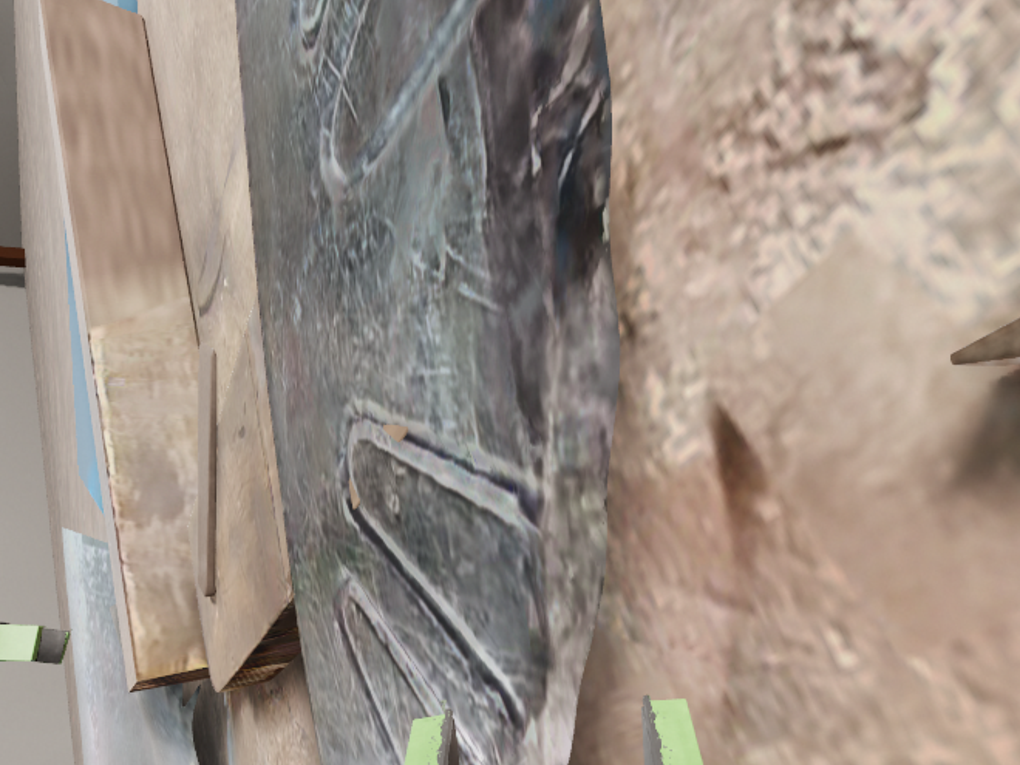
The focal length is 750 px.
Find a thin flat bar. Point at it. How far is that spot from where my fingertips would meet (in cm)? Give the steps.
Where the fingertips would meet: at (553, 745), depth ≈ 15.4 cm
Thin flat bar: at (207, 498), depth ≈ 50.3 cm
Ahead = object depth - fingertip depth = 50.3 - 15.4 = 34.9 cm
Right of the fingertips ≈ -23.3 cm
Down from the fingertips ≈ -3.2 cm
Straight-line distance = √(ahead² + right² + down²) = √(34.9² + (-23.3)² + (-3.2)²) = 42.1 cm
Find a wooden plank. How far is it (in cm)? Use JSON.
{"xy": [144, 472], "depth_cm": 61.2}
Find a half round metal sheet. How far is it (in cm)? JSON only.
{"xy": [503, 299], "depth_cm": 20.5}
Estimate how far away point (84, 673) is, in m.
1.680
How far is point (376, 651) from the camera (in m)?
0.304
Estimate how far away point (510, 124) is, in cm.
19.7
